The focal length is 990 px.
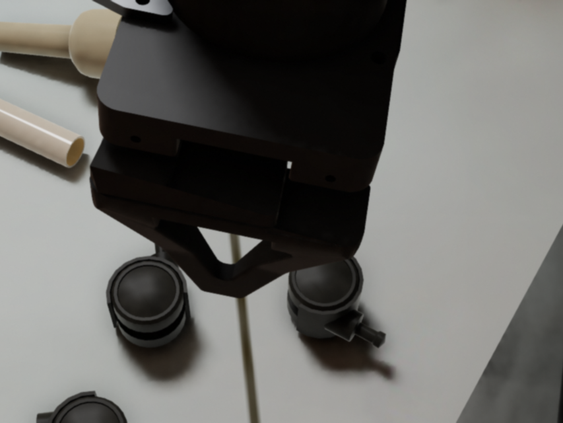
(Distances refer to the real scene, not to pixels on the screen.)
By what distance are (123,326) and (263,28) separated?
28.8 cm

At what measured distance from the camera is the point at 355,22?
227 millimetres

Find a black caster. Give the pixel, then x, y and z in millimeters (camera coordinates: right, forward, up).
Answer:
[323,306], at (20, 468, -45)

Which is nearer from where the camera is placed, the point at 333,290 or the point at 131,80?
the point at 131,80

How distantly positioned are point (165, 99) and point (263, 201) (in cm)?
3.4

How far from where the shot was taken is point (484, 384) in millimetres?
336

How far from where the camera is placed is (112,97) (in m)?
0.218

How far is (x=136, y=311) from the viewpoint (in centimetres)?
46.4

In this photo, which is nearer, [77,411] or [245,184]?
[245,184]

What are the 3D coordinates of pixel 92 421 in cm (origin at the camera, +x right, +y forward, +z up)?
(-8.3, 43.5, -9.2)

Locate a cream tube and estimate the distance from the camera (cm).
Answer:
(19,129), 53.4 cm

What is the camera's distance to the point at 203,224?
0.784 feet

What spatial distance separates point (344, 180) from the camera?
223 millimetres

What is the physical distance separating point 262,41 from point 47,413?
0.278m

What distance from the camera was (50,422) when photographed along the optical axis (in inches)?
17.21

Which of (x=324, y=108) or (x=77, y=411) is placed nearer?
(x=324, y=108)

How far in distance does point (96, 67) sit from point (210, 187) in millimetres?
331

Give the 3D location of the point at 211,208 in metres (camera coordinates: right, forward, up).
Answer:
(-0.017, 0.234, 0.001)

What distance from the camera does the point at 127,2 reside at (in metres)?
0.230
